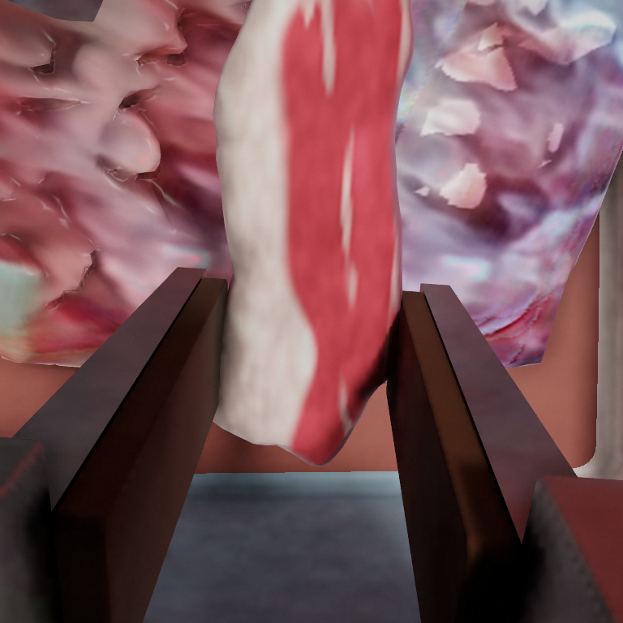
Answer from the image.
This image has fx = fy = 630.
| camera range to the point at (108, 572) (centimeters) | 4 |
| the meat slice at (277, 77) range from camera (centimeters) | 6 |
| camera range to the point at (100, 540) (centimeters) | 4 |
